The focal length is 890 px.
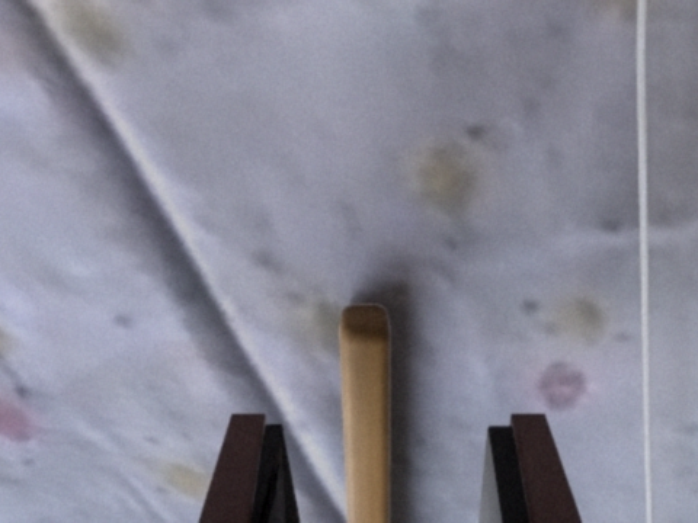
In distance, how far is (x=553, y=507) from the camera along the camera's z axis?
0.321 feet

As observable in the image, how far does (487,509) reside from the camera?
0.362 ft

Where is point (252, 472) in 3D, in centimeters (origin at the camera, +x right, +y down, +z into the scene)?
(-1.1, 2.4, 10.3)

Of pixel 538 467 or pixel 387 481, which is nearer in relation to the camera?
pixel 538 467

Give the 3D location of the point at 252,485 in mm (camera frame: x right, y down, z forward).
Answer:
(-11, 26, 102)

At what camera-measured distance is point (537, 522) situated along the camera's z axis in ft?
0.316

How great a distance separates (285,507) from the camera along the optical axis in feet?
0.378

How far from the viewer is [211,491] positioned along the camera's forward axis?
10.1 centimetres

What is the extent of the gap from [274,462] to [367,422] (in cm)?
2.8

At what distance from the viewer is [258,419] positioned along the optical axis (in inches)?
4.35

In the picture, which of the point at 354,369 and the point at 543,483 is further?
the point at 354,369

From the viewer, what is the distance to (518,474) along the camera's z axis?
103 millimetres

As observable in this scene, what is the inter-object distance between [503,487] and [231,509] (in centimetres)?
3.1

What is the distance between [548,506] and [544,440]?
1.0cm

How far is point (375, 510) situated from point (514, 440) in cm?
4.3

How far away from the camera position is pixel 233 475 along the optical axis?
10.3 cm
